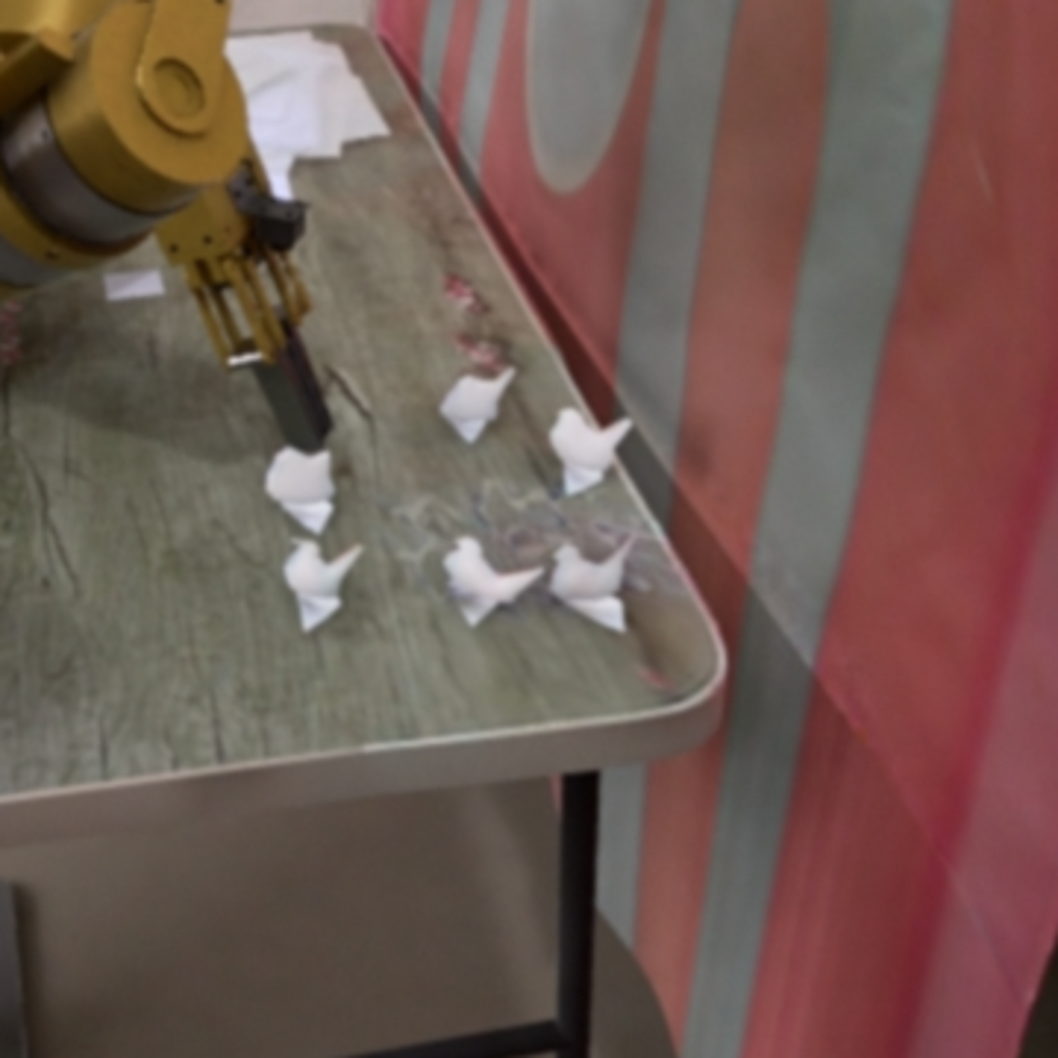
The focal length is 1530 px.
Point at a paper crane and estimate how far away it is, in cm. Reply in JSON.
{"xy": [474, 601], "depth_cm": 84.7}
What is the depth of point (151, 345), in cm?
111.6
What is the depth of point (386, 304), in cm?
116.3
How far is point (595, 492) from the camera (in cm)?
93.9
